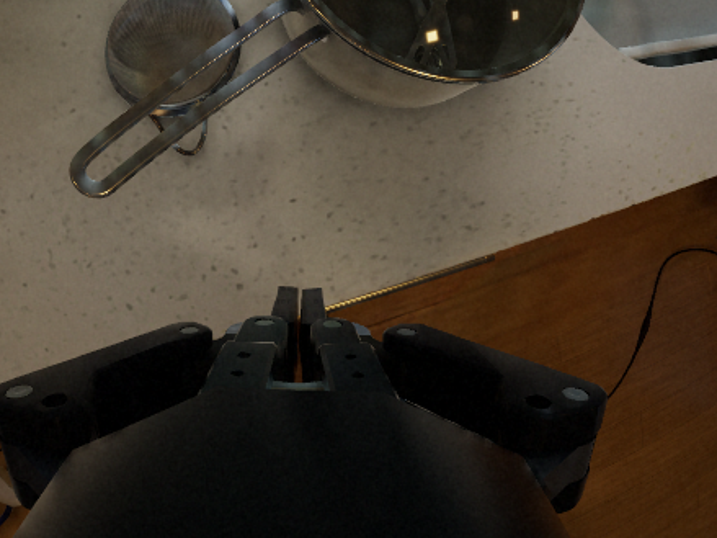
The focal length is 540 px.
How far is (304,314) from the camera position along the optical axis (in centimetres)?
15.4

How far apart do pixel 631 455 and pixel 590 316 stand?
1.699ft

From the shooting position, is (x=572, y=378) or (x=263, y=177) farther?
(x=263, y=177)

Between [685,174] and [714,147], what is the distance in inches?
1.95

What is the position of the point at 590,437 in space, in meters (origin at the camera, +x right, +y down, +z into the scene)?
(0.047, 0.033, 0.098)

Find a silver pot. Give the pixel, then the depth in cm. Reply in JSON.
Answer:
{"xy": [345, 66], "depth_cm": 28.4}

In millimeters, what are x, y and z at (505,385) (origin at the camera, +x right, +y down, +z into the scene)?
(30, 23, 106)

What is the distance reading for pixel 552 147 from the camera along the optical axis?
0.377 m

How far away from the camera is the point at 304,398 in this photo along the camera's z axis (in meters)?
0.051

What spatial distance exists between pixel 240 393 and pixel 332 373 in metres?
0.051

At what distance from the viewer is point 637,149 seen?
39.3cm

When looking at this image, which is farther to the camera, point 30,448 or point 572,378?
point 572,378

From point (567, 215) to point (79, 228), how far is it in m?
0.344

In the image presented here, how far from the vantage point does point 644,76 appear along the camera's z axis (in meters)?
0.389

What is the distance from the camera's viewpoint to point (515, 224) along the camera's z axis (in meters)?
0.377

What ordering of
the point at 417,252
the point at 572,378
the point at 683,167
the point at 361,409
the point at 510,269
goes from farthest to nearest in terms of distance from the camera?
the point at 510,269
the point at 683,167
the point at 417,252
the point at 572,378
the point at 361,409

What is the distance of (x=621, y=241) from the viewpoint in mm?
1432

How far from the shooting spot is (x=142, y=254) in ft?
1.083
